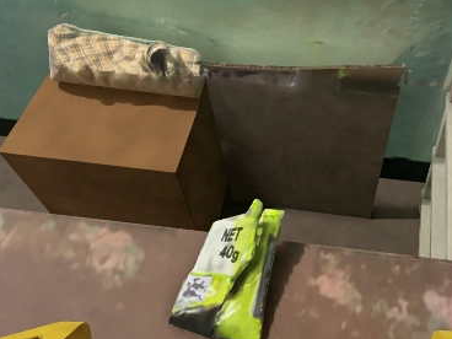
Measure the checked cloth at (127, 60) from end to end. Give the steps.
Real span ≈ 28.2 cm
Endpoints: (49, 50), (204, 71)
Span in pixels = sqrt((204 - 49)^2 + (71 - 50)^2) = 156 px
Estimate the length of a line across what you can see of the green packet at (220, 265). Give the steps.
Real span ≈ 3.1 cm
Endpoints: (199, 254), (239, 275)
Span in pixels = sqrt((239 - 199)^2 + (275 - 254)^2) = 45 px
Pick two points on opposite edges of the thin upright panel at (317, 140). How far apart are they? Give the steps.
Real span ≈ 33.1 cm
Endpoints: (220, 139), (388, 141)
Span in pixels = sqrt((388 - 220)^2 + (141 - 139)^2) = 168 px
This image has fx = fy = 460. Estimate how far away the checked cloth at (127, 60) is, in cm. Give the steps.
Depth = focal length * real span / span in pixels = 460 * 28.2 / 156 = 83.2 cm
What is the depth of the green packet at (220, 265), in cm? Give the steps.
Depth = focal length * real span / span in pixels = 460 * 3.1 / 45 = 31.7 cm
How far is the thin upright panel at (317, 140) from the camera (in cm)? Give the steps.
Depth = focal length * real span / span in pixels = 460 * 33.1 / 168 = 90.6 cm
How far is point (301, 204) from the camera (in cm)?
109.7
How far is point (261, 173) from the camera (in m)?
1.026
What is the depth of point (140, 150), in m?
0.816
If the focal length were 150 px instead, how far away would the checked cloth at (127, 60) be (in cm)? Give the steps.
Depth = focal length * real span / span in pixels = 150 * 28.2 / 156 = 27.1 cm
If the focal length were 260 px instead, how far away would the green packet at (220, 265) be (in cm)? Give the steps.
Depth = focal length * real span / span in pixels = 260 * 3.1 / 45 = 17.9 cm
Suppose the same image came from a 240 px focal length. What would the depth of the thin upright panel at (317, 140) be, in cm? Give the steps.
Depth = focal length * real span / span in pixels = 240 * 33.1 / 168 = 47.3 cm
